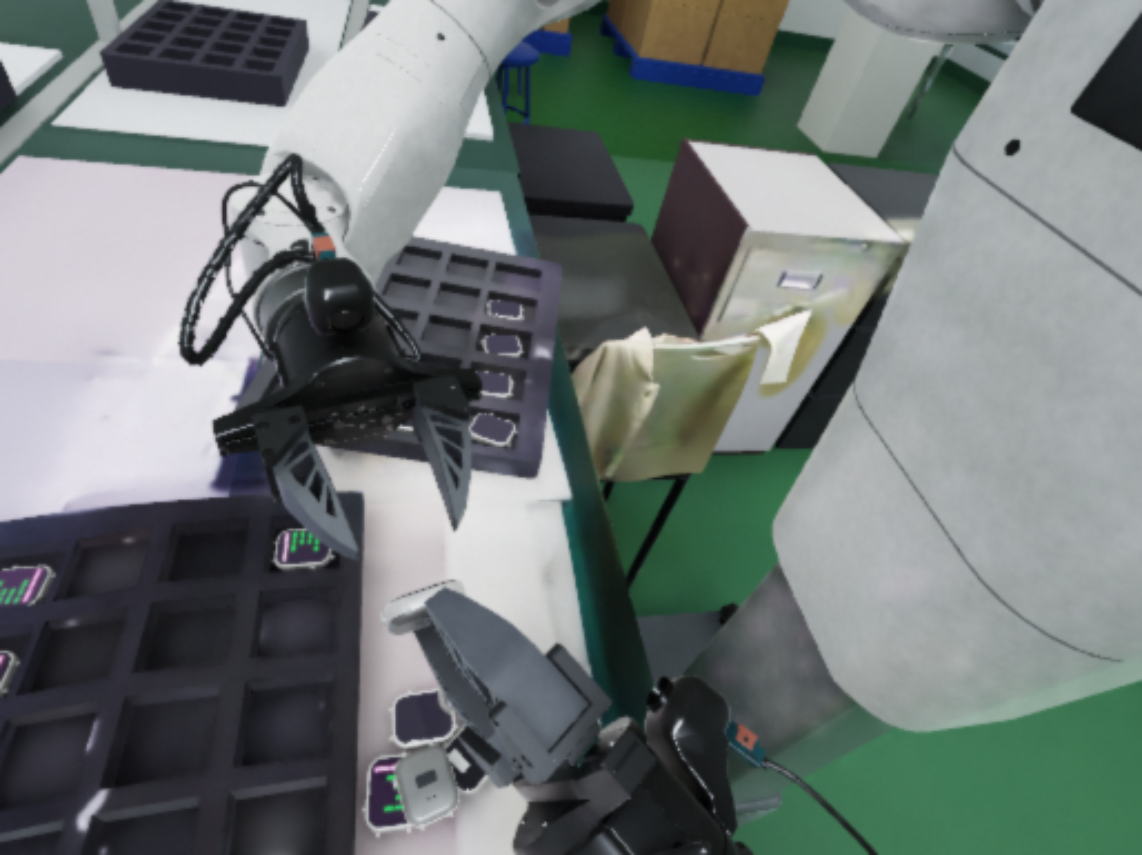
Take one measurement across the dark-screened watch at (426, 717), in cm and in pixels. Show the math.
Physical size ≈ 4.5 cm
Opposite edges: (393, 720), (455, 716)
Apparent size = √((455 - 393)² + (720 - 716)²) = 62 px
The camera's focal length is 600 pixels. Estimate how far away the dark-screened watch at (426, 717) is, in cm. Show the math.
Depth = focal length × physical size / apparent size = 600 × 4.5 / 62 = 43.5 cm
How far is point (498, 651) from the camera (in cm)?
24.5
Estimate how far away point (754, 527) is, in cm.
162.2
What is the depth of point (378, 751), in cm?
43.3
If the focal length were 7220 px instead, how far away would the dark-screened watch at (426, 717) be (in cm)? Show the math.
Depth = focal length × physical size / apparent size = 7220 × 4.5 / 62 = 524.0 cm
